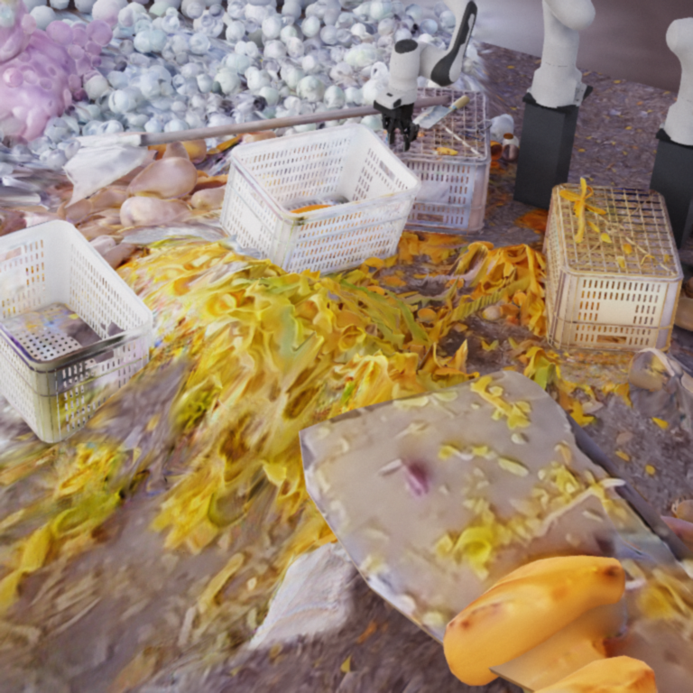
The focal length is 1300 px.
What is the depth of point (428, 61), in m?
3.86
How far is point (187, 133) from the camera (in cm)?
427.5
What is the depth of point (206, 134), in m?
4.28
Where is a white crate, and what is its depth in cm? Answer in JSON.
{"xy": [286, 226], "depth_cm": 381.6}
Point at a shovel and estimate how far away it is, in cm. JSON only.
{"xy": [105, 170], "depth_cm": 411.3}
